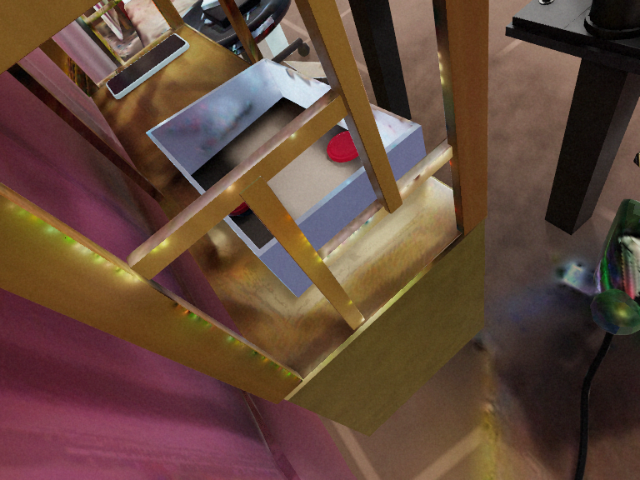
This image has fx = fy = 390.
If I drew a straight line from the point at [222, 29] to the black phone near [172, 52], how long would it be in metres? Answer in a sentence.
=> The distance from the point at [222, 29] to the black phone near [172, 52] is 0.297 m.
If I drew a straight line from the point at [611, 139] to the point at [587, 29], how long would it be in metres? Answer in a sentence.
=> The distance from the point at [611, 139] to the point at [587, 29] is 0.171 m.
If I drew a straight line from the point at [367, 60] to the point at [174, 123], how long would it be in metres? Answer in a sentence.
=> The distance from the point at [367, 60] to the point at [174, 123] is 0.520 m.
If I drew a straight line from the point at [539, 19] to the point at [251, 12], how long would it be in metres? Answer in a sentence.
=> The distance from the point at [539, 19] to the point at [251, 12] is 0.754 m.
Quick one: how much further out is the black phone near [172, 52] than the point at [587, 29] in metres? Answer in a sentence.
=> Taking the point at [587, 29] as the reference, the black phone near [172, 52] is farther away by 0.333 m.
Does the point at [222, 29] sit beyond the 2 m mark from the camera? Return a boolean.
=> false
